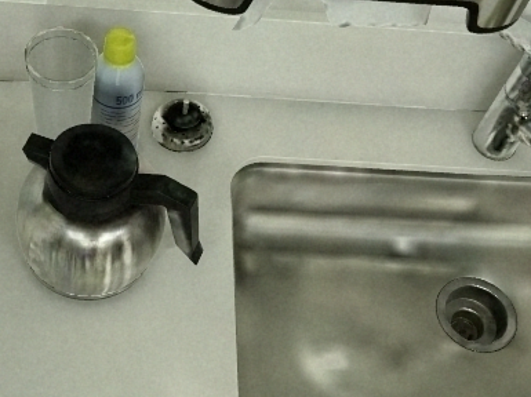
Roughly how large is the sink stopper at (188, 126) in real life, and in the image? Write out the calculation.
Physical span ≈ 7.8 cm
Opposite edges: (153, 118), (212, 132)
Span in the image = sqrt((212 - 153)^2 + (132 - 118)^2) = 61 px
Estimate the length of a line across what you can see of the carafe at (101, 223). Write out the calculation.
Physical span ≈ 20.3 cm
Opposite edges: (16, 209), (199, 241)
Span in the image = sqrt((199 - 16)^2 + (241 - 209)^2) = 186 px
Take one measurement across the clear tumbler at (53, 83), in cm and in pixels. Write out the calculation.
Physical span ≈ 7.3 cm
Opposite edges: (30, 87), (94, 77)
Span in the image = sqrt((94 - 30)^2 + (87 - 77)^2) = 65 px
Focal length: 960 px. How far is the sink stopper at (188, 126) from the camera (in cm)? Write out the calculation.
Distance = focal length * physical span / span in the image = 960 * 7.8 / 61 = 122.8 cm
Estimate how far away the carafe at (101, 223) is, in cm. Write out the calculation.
Distance = focal length * physical span / span in the image = 960 * 20.3 / 186 = 104.8 cm
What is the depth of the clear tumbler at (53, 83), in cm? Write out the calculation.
Distance = focal length * physical span / span in the image = 960 * 7.3 / 65 = 107.8 cm
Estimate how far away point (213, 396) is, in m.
1.053
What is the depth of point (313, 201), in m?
1.303
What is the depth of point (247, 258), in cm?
131.1
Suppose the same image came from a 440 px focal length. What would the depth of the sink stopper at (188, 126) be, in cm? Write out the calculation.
Distance = focal length * physical span / span in the image = 440 * 7.8 / 61 = 56.3 cm
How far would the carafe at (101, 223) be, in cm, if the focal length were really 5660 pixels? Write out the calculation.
Distance = focal length * physical span / span in the image = 5660 * 20.3 / 186 = 617.7 cm
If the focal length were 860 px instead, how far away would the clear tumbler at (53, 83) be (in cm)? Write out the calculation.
Distance = focal length * physical span / span in the image = 860 * 7.3 / 65 = 96.6 cm
